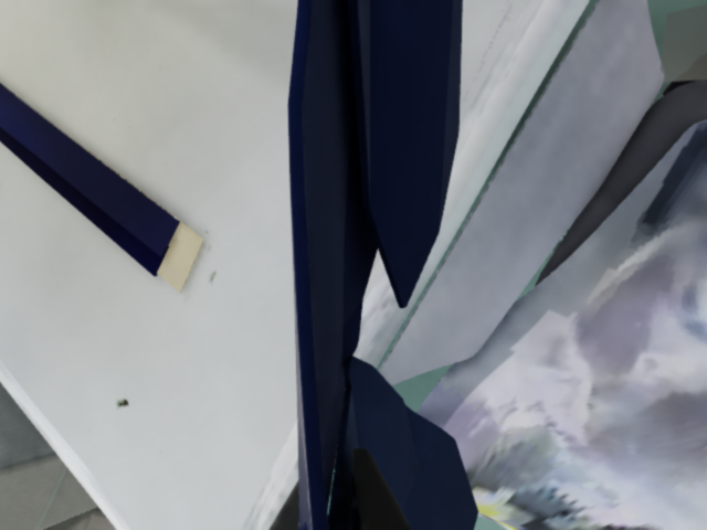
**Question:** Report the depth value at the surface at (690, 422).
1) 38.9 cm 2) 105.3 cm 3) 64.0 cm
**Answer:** 1

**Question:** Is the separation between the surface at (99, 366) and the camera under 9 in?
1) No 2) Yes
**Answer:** 1

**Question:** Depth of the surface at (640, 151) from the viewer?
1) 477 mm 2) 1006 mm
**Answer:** 1

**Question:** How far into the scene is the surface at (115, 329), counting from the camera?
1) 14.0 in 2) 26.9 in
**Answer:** 1

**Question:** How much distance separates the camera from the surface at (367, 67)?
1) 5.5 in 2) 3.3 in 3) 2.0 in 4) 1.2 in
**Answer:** 2

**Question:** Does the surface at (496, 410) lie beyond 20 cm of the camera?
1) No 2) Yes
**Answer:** 2

